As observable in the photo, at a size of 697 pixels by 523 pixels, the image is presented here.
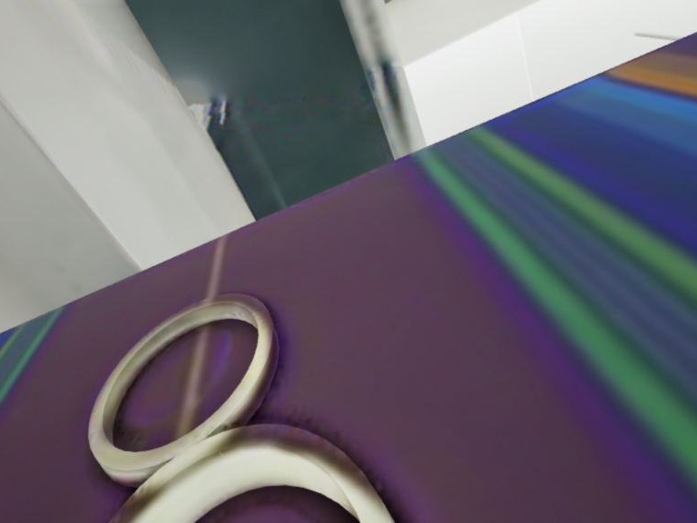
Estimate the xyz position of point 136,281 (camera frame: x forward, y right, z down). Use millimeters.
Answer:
(108, -58, 5)

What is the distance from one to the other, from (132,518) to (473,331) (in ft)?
0.151

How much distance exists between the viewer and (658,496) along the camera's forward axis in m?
0.037

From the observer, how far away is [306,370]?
0.199 feet

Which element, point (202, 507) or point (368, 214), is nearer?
point (202, 507)

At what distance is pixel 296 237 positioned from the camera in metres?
0.093

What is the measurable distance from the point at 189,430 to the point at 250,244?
49mm

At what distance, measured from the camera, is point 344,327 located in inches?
2.56

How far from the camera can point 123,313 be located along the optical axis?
96 millimetres

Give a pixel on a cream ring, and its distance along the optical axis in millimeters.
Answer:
(238, 458), 47 millimeters

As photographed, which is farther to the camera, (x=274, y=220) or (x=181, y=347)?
(x=274, y=220)

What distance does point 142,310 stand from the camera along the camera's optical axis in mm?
94

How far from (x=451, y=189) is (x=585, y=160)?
0.073 feet

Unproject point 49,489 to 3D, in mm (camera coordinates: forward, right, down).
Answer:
(60, -47, 36)

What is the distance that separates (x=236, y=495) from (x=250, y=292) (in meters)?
0.040

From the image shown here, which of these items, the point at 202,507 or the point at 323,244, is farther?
the point at 323,244

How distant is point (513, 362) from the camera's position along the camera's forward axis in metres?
0.050

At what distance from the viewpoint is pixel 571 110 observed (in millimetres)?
91
